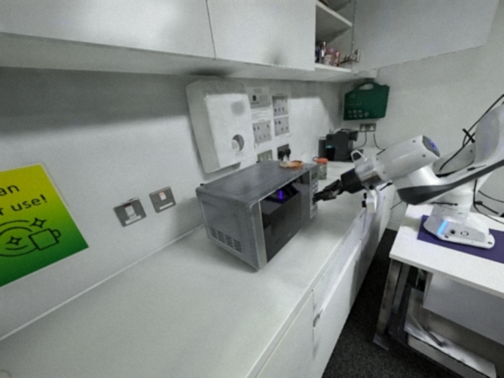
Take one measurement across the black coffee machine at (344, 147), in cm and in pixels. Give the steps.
Real span ≈ 26.6 cm
Edge pixels: (344, 129), (344, 162)
Span in the image = 162 - 129 = 33 px
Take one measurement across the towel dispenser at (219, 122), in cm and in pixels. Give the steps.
Real span ≈ 26.6 cm
Edge pixels: (193, 128), (251, 116)
Span in the image = √((251 - 193)² + (128 - 116)²) = 59 px
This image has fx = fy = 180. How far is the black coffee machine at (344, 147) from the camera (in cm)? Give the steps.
Depth = focal length · real span / span in the image = 180 · 26.6 / 33 = 145.1 cm
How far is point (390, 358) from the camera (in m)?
1.033
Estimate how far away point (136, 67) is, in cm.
56.4
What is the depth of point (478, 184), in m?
0.745
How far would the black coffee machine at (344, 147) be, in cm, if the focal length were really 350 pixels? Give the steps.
Depth = focal length · real span / span in the image = 350 · 26.6 / 33 = 282.1 cm
